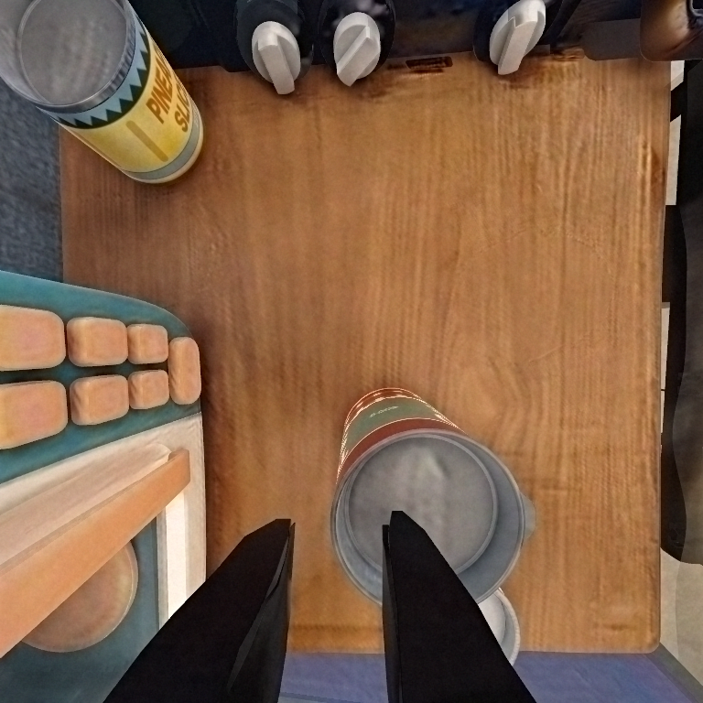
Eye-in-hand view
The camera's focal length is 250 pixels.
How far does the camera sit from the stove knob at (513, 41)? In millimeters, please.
142
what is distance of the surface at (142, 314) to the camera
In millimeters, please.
118
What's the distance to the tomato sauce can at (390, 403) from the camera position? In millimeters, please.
125
